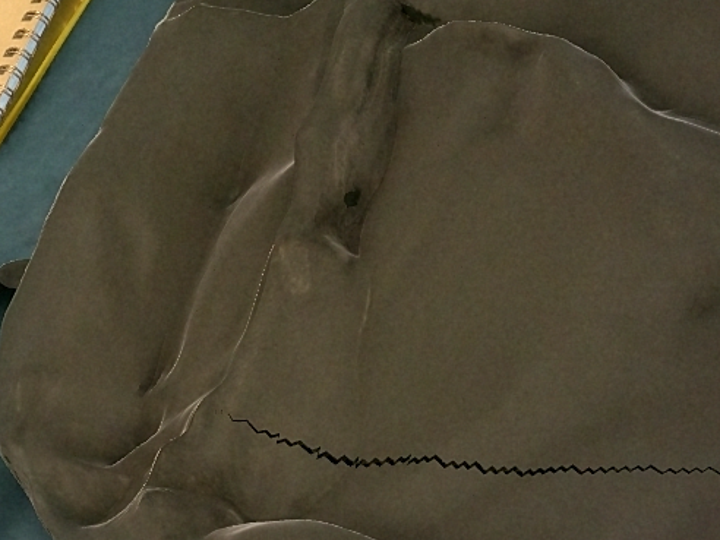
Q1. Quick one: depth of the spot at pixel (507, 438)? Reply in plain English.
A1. The spot at pixel (507, 438) sits about 24.8 in away.

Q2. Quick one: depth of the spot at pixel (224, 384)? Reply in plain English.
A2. The spot at pixel (224, 384) sits about 26.2 in away.

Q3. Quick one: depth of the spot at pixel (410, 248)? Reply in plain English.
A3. The spot at pixel (410, 248) sits about 26.6 in away.

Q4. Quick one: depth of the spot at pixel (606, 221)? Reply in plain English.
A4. The spot at pixel (606, 221) sits about 25.2 in away.

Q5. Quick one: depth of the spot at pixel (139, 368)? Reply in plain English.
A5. The spot at pixel (139, 368) sits about 27.8 in away.

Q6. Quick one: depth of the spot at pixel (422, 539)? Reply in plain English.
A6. The spot at pixel (422, 539) sits about 24.6 in away.

